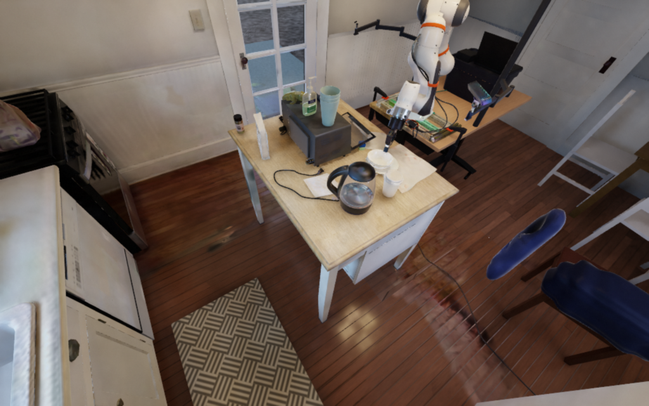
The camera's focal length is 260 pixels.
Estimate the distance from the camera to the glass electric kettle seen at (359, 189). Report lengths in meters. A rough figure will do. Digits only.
1.0
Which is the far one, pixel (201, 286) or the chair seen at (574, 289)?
pixel (201, 286)
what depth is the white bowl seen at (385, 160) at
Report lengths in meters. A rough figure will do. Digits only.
1.4
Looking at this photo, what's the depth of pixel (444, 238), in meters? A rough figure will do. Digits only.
2.2
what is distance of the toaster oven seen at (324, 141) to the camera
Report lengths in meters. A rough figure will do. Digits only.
1.2
